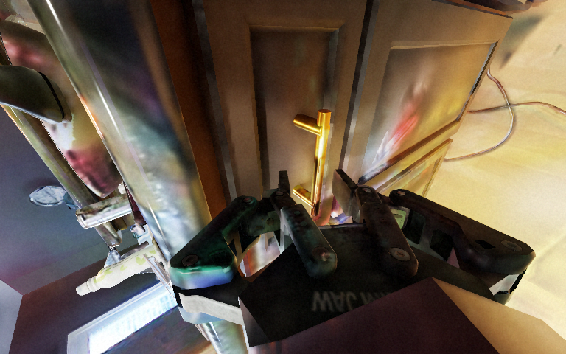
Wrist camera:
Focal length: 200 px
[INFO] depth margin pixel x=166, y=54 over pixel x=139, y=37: 3.8 centimetres
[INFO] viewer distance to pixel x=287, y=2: 13.0 centimetres
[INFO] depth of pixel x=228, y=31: 11.6 centimetres
